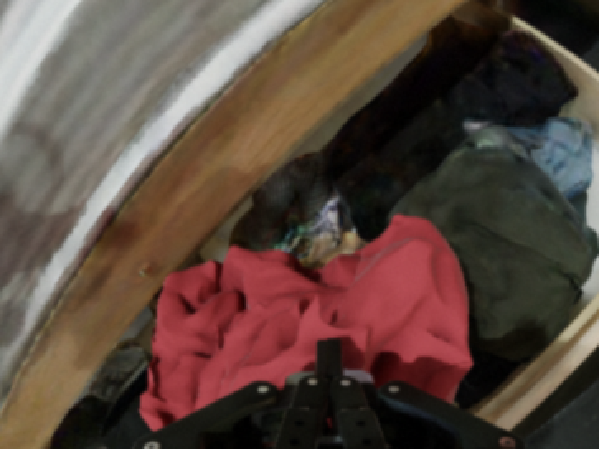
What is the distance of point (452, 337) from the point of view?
0.644 ft

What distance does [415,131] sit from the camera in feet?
1.654

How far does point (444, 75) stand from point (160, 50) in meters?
0.447

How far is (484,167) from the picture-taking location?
444mm

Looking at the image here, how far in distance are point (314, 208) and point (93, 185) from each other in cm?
34.0

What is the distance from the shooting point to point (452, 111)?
0.512 m

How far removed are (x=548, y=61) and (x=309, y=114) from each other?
0.366 metres

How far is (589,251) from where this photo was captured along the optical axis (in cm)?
31.1

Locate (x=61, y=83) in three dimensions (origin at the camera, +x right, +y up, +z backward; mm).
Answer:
(-135, 84, -185)

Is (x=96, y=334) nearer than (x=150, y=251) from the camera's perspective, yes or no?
No

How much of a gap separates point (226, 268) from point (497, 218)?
28.0 cm

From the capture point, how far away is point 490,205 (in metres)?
0.391

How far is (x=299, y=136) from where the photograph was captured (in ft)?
1.201

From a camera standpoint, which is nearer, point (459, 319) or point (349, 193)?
point (459, 319)

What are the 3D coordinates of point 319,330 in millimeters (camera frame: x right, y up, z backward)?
(10, -56, -200)

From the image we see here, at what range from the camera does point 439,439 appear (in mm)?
113

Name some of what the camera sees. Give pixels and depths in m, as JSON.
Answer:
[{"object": "dark clothing", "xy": [457, 60], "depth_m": 0.527}]

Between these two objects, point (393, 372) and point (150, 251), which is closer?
point (393, 372)
